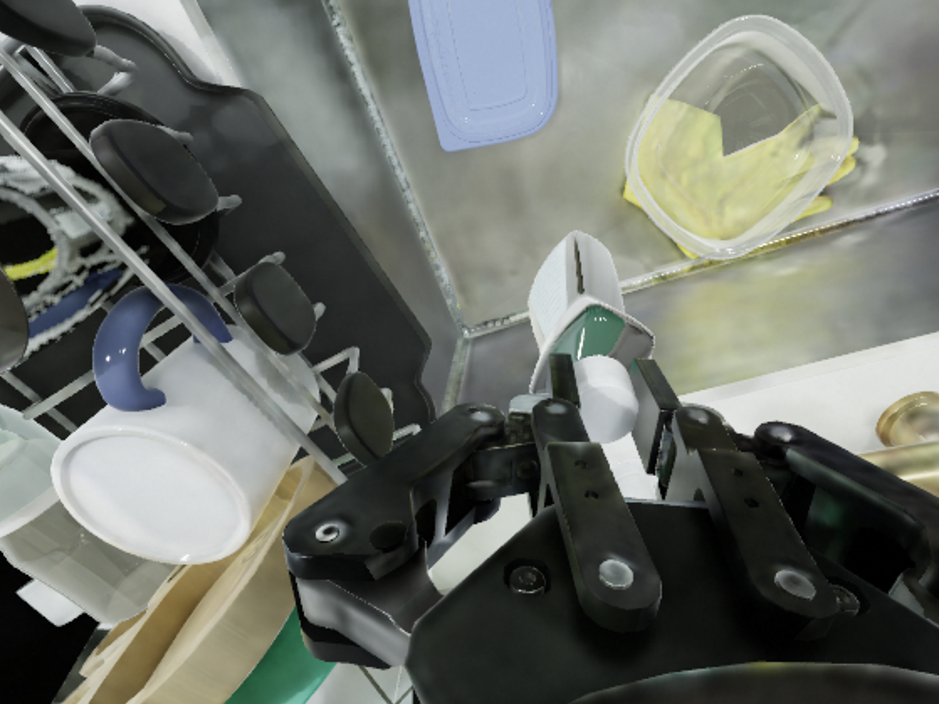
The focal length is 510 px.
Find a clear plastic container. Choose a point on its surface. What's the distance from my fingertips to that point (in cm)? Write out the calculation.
Where the fingertips would meet: at (596, 387), depth ≈ 17.1 cm
Clear plastic container: at (728, 148), depth ≈ 48.0 cm
Forward = object depth − fingertip depth = 48.0 − 17.1 = 30.9 cm
Right of the fingertips ≈ 17.9 cm
Down from the fingertips ≈ -23.4 cm
Straight-line distance = √(forward² + right² + down²) = √(30.9² + 17.9² + (-23.4)²) = 42.7 cm
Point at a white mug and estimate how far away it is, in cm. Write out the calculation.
Location: (199, 499)
Edges: (97, 387), (245, 540)
Size in the image = √((245 − 97)² + (540 − 387)²) = 213 px
True size ≈ 8.6 cm
Depth = focal length × true size / size in the image = 510 × 8.6 / 213 = 20.6 cm
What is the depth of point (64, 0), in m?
0.17
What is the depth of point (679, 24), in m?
0.44
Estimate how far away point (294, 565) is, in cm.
8.1
